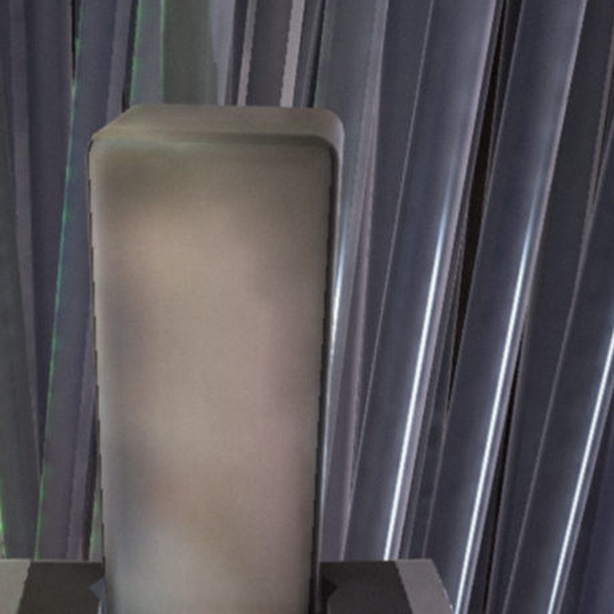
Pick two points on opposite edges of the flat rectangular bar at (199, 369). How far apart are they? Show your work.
Real span ≈ 2.7 cm
Endpoints: (94, 369), (330, 369)
Span in pixels = 330 − 94 = 236 px
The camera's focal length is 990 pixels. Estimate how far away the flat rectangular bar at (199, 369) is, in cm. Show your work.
Depth = focal length × real span / span in pixels = 990 × 2.7 / 236 = 11.3 cm
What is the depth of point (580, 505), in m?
0.197
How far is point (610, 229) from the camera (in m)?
0.176
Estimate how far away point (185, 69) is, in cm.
16.3
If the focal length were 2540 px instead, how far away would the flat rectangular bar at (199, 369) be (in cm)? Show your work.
Depth = focal length × real span / span in pixels = 2540 × 2.7 / 236 = 29.1 cm
